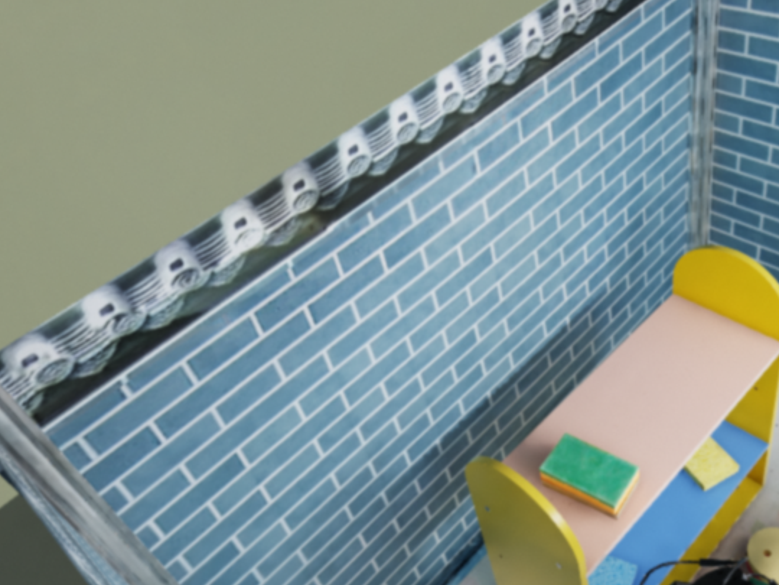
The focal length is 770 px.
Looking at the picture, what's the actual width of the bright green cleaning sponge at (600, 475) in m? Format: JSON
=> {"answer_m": 0.071}
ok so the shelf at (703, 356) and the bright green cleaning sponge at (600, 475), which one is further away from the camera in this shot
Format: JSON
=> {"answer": "shelf"}
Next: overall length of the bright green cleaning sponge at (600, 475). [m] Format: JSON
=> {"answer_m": 0.116}
